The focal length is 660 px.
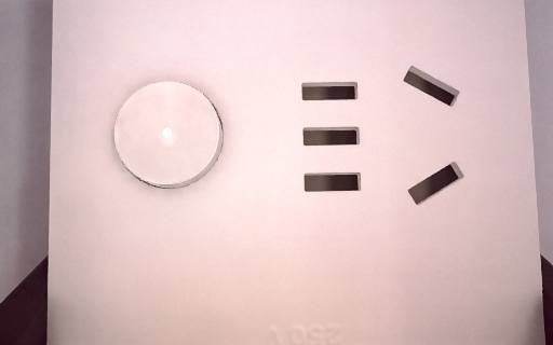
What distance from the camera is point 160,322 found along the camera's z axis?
8.8 centimetres

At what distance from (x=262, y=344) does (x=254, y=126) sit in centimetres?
3.0

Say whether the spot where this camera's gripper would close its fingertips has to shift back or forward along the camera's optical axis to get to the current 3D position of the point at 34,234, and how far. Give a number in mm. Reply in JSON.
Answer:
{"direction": "forward", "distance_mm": 21}

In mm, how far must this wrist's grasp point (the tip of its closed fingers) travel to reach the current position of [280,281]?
19

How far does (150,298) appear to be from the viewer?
8.8 centimetres

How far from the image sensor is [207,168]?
90 mm

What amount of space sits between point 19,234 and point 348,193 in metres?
0.071

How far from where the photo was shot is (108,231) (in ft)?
0.292

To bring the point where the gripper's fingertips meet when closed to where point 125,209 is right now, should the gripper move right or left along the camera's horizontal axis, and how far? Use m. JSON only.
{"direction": "left", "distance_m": 0.023}

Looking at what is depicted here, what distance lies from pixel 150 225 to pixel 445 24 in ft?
0.164

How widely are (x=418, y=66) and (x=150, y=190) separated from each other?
0.135 ft

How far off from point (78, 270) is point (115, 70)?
2.8cm

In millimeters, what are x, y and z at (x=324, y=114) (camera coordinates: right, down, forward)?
(7, -8, 91)

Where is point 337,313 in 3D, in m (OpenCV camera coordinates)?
(0.008, 0.019, 0.088)

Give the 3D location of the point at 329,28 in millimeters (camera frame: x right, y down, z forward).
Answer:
(8, -20, 93)

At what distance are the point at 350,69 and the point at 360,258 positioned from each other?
2.6 centimetres

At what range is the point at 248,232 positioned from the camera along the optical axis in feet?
0.293

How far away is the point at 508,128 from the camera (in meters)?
0.091

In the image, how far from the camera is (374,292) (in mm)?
89

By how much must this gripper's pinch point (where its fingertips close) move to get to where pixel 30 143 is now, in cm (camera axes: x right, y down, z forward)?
(-5.1, -2.1, 2.2)

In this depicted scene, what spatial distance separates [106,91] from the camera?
0.091 m

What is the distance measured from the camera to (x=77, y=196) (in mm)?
90
